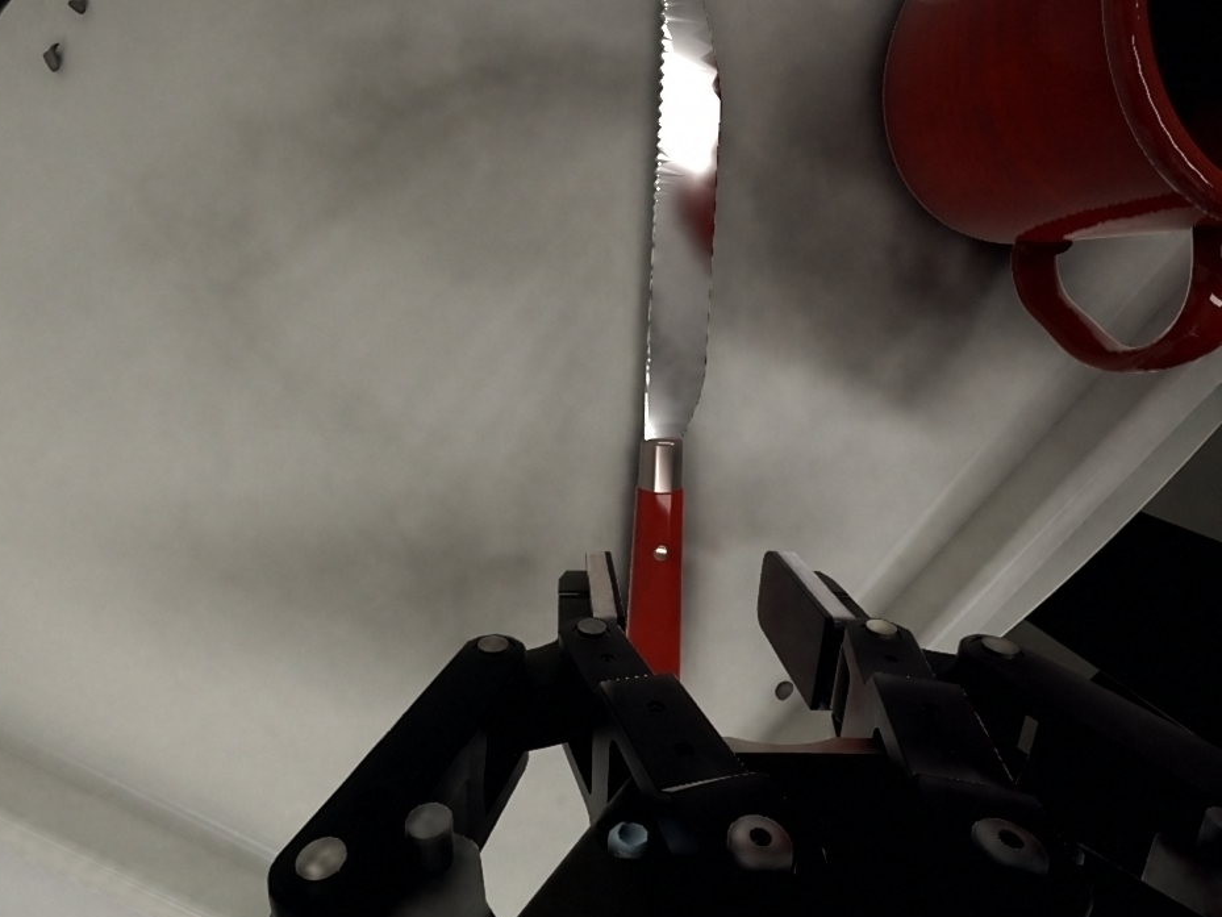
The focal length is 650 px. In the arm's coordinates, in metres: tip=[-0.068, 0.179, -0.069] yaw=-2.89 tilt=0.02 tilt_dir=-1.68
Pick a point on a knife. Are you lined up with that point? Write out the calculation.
Knife: at (649, 634)
Spot straight below the gripper: (669, 553)
Offset right in the picture ≈ -0.005 m
Offset up in the picture ≈ -0.027 m
Picture right, in the arm's axes = (cos(yaw), sin(yaw)) = (cos(-2.89), sin(-2.89)) = (-0.969, -0.249)
Picture up, in the arm's axes = (-sin(yaw), cos(yaw)) = (0.249, -0.969)
Move = offset right × picture right + offset up × picture up = -0.005 × (-0.969, -0.249) + (-0.027) × (0.249, -0.969) = (-0.002, 0.027) m
New position = tip + move = (-0.068, 0.179) + (-0.002, 0.027) = (-0.070, 0.206) m
Length of the move = √((-0.002)² + 0.027²) = 0.027 m
Lined up (within 0.02 m)? 0.027 ≥ 0.02, so no
